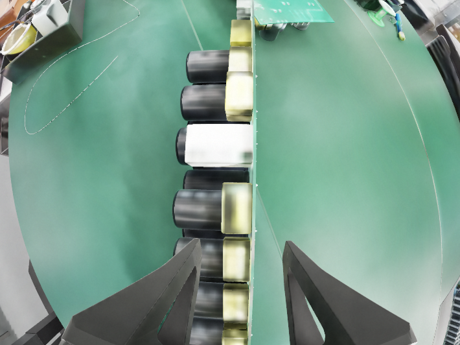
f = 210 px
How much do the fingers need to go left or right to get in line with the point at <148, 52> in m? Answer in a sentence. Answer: That's 0.171 m to the left.
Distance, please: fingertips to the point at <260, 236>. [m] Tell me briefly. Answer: 0.200 m, roughly.
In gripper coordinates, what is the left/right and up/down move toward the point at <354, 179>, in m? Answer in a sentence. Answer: You'd move 0.200 m to the right and 0.067 m down.
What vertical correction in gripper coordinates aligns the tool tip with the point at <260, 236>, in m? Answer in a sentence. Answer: The TCP, moving up or down in the gripper's own frame to center on the point at <260, 236>, needs to go 0.127 m down.
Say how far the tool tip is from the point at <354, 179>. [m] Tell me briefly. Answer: 0.308 m.
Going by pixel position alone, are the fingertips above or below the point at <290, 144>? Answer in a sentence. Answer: In the picture, the fingertips are below the point at <290, 144>.
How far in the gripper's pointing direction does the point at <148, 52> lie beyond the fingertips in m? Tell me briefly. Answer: Roughly 0.277 m.
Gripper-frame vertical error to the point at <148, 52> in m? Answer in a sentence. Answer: Jog 0.152 m up.
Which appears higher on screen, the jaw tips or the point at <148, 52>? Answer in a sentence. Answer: In the photo, the point at <148, 52> appears higher than the jaw tips.
